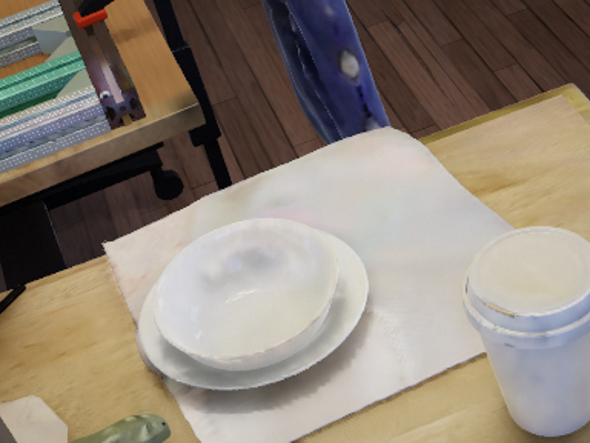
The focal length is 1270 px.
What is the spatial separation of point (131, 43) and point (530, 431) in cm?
74.0

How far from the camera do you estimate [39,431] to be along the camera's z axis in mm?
909

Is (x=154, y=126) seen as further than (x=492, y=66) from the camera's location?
No

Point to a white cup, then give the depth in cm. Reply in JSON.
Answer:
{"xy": [572, 379], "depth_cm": 76.3}

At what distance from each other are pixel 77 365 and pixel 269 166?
66.16 inches

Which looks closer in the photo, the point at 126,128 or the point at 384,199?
the point at 384,199

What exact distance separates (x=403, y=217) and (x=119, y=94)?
39.2 cm

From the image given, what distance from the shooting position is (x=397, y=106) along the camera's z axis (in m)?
2.677

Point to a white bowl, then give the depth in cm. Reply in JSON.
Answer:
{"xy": [238, 293], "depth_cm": 96.1}

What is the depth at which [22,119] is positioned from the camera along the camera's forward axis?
4.100 feet

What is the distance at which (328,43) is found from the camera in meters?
1.192

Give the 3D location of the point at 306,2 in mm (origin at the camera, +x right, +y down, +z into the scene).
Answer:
(11, -204, 1180)

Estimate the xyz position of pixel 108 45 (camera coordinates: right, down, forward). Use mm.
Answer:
(-193, -182, 1318)

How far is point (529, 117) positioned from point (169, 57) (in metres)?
0.444

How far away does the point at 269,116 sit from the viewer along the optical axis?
9.046 ft

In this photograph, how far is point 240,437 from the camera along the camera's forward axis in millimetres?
863

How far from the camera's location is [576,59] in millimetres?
2661

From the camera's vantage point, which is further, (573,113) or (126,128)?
(126,128)

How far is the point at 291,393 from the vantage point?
0.883 metres
